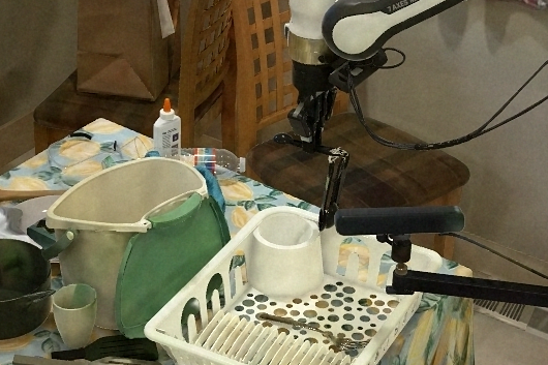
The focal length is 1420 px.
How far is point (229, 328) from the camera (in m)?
2.412
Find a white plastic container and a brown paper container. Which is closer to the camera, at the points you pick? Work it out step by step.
White plastic container: pixel (287, 273), depth ≈ 250.6 cm
Brown paper container: pixel (120, 17), depth ≈ 363.6 cm
Depths: 250.6 < 363.6
Answer: white plastic container
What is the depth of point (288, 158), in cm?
352.1
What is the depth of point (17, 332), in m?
2.390
